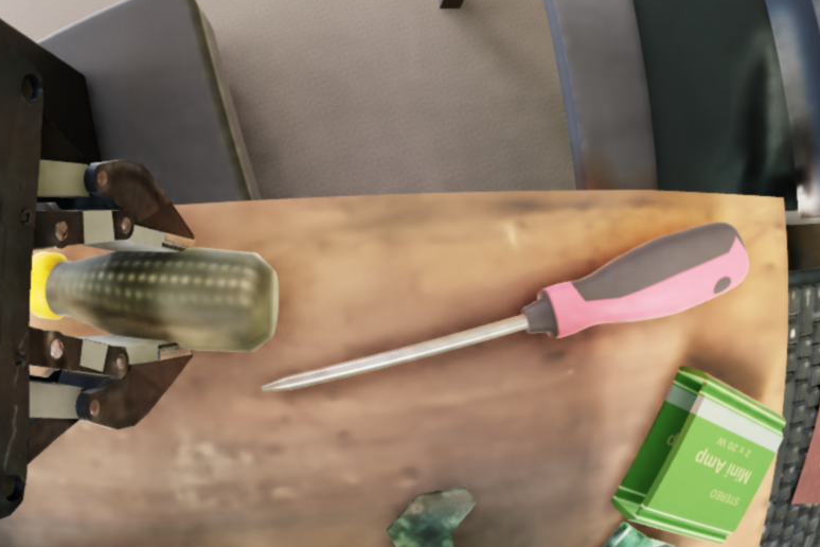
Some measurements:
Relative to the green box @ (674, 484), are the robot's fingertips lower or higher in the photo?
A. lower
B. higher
B
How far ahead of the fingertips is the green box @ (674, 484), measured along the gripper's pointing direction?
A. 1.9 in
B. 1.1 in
A
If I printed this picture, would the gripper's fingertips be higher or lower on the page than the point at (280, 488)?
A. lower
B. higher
B
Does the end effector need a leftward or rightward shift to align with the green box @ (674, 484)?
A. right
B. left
A
